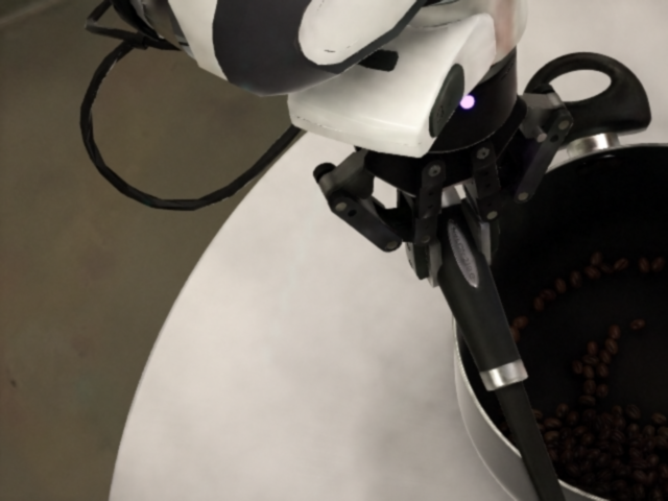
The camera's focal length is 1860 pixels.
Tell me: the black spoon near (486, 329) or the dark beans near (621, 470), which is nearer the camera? black spoon
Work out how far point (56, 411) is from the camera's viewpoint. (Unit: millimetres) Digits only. 2020
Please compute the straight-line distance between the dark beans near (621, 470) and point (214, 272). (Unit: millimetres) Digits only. 302
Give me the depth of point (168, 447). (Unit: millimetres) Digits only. 1182
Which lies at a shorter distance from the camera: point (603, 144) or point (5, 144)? point (603, 144)
